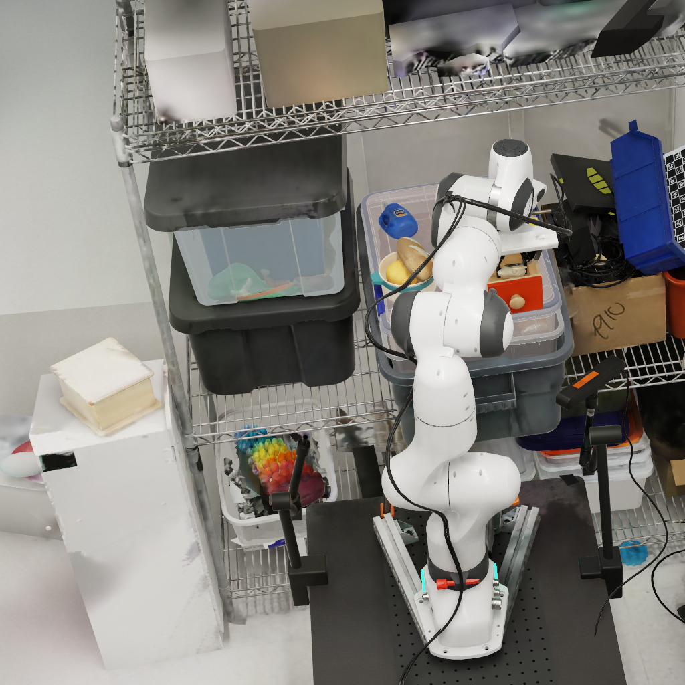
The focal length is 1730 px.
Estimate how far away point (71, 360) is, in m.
3.894
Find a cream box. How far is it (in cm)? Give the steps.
Pixel: (103, 390)
Opposite edges: (87, 348), (125, 425)
Apparent size = sqrt((125 - 87)^2 + (425 - 348)^2) = 86 px
True size: about 19.9 cm
Distance from the camera = focal length * true size / apparent size = 1730 * 19.9 / 86 = 400.3 cm
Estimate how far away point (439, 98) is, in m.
3.406
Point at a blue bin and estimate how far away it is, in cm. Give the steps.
Pixel: (651, 249)
Opposite edges: (627, 132), (658, 272)
Apparent size = sqrt((658 - 627)^2 + (272 - 132)^2) = 143 px
True size: about 34.3 cm
Distance from the camera = focal length * true size / apparent size = 1730 * 34.3 / 143 = 415.0 cm
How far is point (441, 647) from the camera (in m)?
3.342
